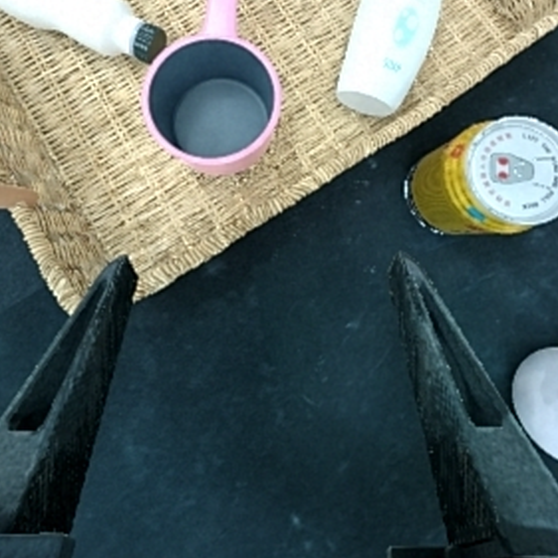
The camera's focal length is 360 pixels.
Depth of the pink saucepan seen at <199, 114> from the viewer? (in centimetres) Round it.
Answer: about 24 centimetres
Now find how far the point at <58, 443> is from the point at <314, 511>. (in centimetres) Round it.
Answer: about 23 centimetres
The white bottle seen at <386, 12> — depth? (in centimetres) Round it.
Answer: about 21 centimetres
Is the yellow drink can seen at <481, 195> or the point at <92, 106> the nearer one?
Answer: the yellow drink can seen at <481, 195>
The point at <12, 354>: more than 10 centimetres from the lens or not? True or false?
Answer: true
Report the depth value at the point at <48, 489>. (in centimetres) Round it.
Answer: about 9 centimetres
